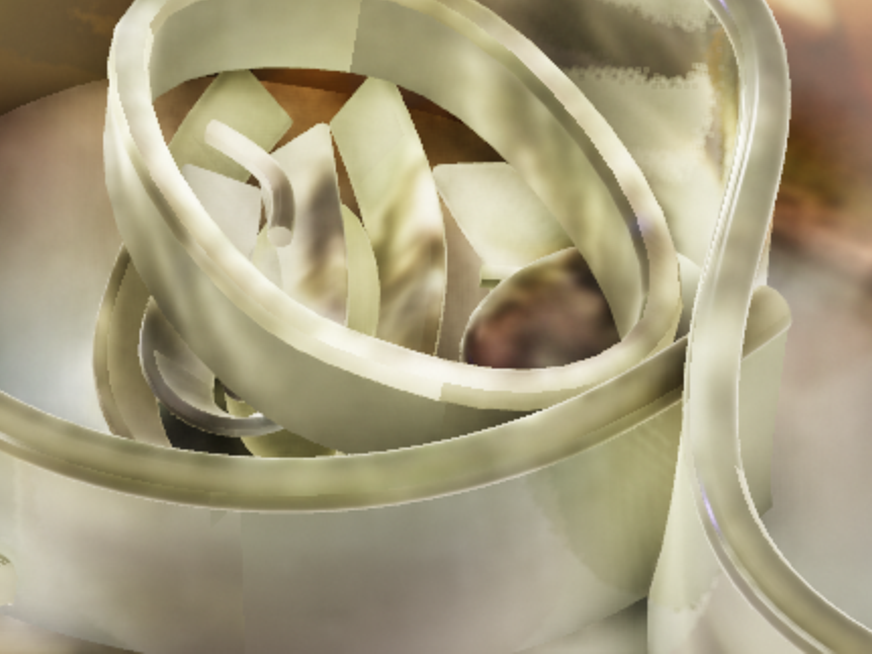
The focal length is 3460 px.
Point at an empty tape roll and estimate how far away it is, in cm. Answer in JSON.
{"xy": [227, 294], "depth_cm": 37.0}
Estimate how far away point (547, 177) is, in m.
0.404
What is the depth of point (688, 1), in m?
0.389
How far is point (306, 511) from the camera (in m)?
0.342
